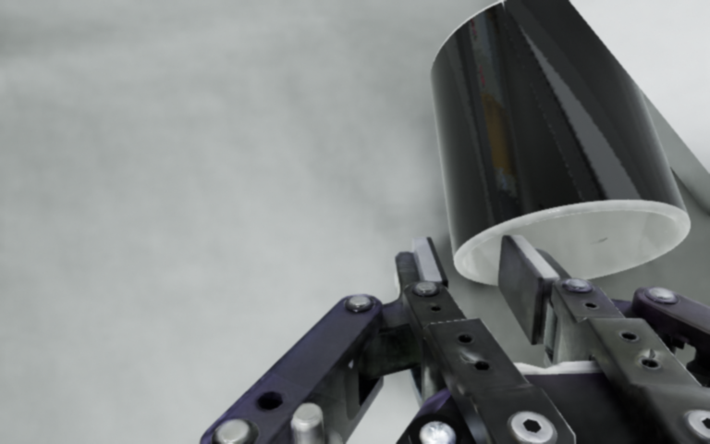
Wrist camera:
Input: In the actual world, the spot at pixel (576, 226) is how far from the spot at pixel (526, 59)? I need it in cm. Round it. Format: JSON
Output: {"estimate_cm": 8}
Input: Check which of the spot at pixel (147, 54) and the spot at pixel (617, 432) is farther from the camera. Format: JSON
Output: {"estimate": "spot at pixel (147, 54)"}
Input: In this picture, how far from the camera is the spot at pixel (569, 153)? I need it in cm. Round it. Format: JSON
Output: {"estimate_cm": 14}
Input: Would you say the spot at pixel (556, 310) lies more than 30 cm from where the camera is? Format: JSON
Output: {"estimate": false}
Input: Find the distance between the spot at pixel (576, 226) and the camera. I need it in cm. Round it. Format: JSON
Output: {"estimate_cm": 21}
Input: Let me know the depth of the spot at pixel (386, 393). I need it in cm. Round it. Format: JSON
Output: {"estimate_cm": 17}
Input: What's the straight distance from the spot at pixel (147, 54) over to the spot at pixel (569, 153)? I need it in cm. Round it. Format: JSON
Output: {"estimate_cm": 19}
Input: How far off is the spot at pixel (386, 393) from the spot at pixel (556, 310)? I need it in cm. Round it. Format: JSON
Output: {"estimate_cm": 8}
